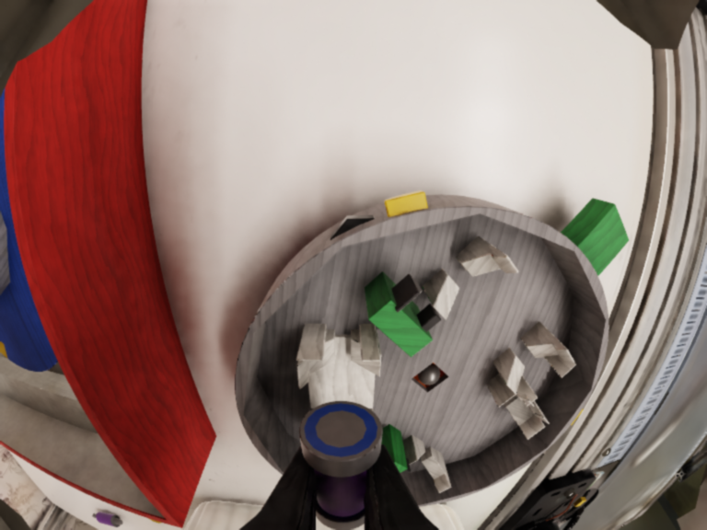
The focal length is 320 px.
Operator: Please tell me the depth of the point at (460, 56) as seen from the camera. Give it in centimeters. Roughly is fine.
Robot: 10 cm.
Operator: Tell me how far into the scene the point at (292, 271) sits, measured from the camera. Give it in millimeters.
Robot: 87 mm.
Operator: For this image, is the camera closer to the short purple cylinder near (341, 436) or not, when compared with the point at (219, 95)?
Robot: Yes.
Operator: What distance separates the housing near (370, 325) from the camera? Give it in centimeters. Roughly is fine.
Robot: 12 cm.
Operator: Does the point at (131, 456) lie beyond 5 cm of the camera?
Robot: Yes.
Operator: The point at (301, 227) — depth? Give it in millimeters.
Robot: 122 mm.
